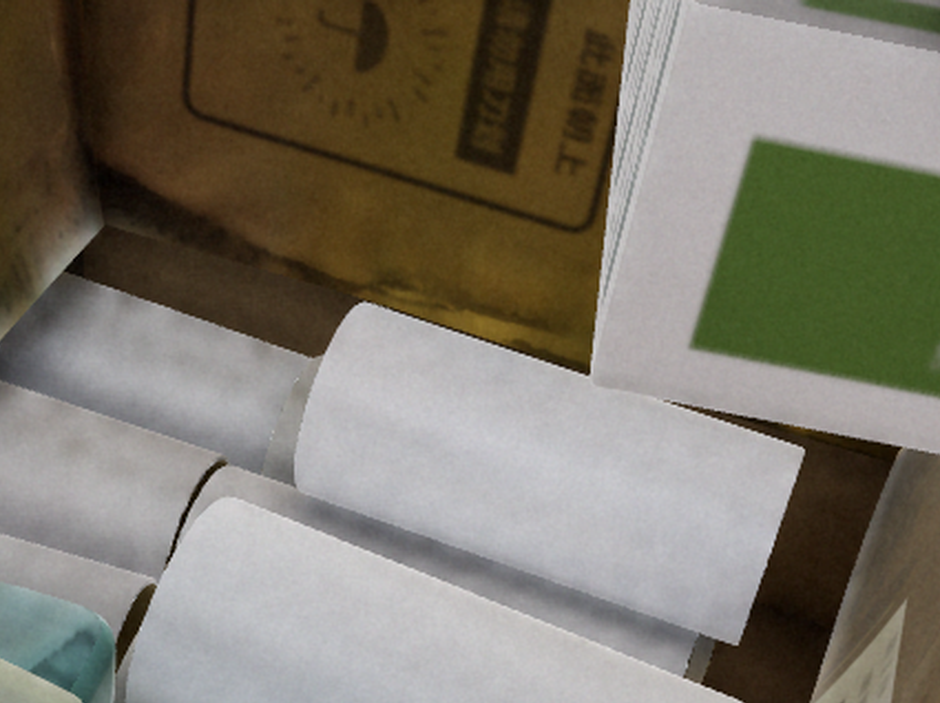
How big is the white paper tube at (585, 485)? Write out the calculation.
True span ≈ 9.9 cm
Endpoints: (309, 393), (771, 547)
Apparent span = √((771 − 309)² + (547 − 393)²) = 487 px
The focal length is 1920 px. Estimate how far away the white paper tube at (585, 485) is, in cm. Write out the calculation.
Depth = focal length × true span / apparent span = 1920 × 9.9 / 487 = 39.0 cm
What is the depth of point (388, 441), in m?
0.395
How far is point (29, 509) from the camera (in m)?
0.416
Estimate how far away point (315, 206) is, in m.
0.431
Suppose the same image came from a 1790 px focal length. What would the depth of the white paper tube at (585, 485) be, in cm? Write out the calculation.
Depth = focal length × true span / apparent span = 1790 × 9.9 / 487 = 36.4 cm
